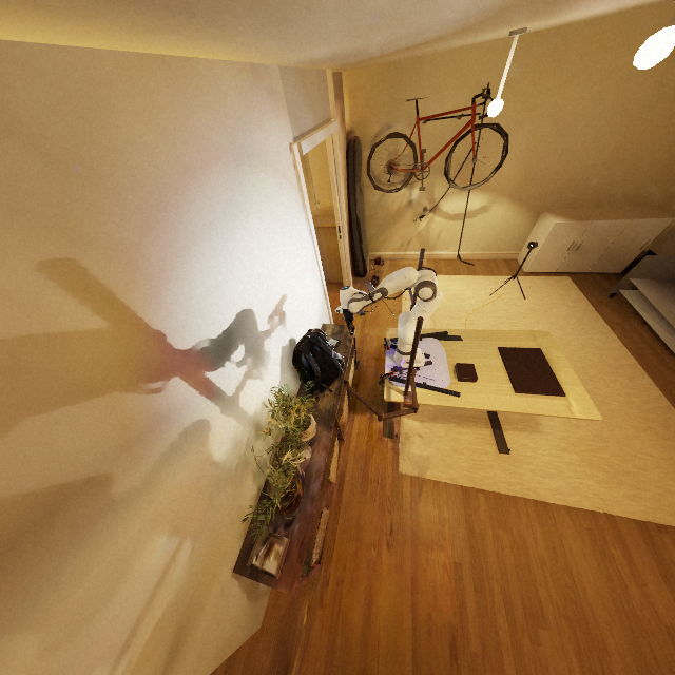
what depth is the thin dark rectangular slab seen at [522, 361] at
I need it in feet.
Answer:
about 4.9 ft
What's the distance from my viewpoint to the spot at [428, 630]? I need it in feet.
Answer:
about 4.5 ft
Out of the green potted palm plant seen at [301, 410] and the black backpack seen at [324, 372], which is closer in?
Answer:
the green potted palm plant
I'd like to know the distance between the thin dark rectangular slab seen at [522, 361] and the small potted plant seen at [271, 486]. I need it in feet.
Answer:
about 6.0 ft
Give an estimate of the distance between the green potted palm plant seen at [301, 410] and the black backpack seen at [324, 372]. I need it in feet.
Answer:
about 1.6 ft
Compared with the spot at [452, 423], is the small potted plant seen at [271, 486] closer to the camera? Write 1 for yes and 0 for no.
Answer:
1
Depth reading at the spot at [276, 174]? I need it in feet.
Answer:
about 4.1 ft
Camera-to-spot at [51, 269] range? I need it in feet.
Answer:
about 1.5 ft
